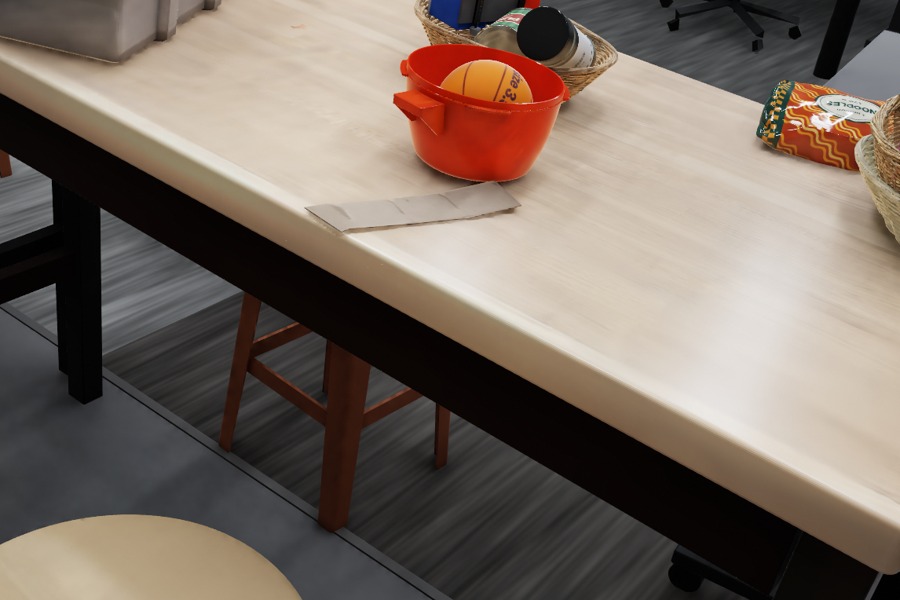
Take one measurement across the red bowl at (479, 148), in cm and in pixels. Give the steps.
Actual size ≈ 13.5 cm
Opposite edges: (397, 93), (551, 131)
Size in pixels = √((551 − 397)² + (131 − 93)²) = 159 px
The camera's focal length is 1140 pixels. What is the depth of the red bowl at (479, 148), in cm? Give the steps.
Distance from the camera = focal length × actual size ÷ size in pixels = 1140 × 13.5 ÷ 159 = 96.8 cm
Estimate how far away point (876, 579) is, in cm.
71.5
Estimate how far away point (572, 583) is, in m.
2.018
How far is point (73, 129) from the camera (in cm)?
103.5
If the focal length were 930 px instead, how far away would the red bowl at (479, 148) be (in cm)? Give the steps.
Distance from the camera = focal length × actual size ÷ size in pixels = 930 × 13.5 ÷ 159 = 79.0 cm
